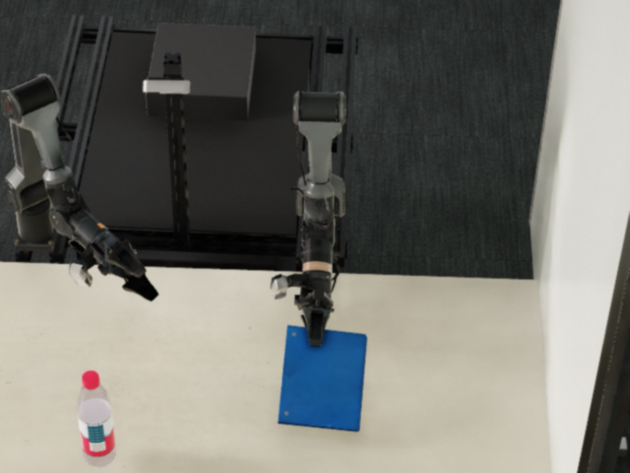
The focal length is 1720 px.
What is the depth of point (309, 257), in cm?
330.5
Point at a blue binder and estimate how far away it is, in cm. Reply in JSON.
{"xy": [319, 383], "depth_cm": 324.8}
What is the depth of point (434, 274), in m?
4.615
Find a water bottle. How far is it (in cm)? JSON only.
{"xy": [93, 452], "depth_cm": 317.8}
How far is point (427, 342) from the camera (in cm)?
343.7
